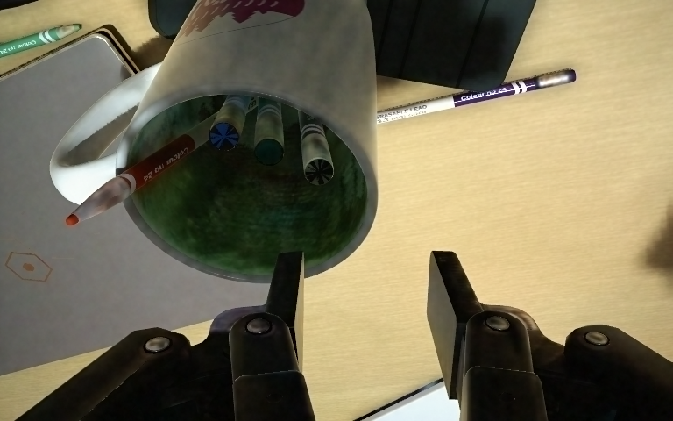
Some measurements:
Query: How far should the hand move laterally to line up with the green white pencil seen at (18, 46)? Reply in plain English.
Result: The off-center distance of the green white pencil seen at (18, 46) from the gripper centerline is 18.4 centimeters to the left.
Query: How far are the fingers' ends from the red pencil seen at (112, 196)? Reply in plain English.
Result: Measured at the fingertips, my distance to the red pencil seen at (112, 196) is 7.9 centimeters.
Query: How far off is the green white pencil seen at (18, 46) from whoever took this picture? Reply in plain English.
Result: Measured from the camera, the green white pencil seen at (18, 46) is 34.4 centimeters away.
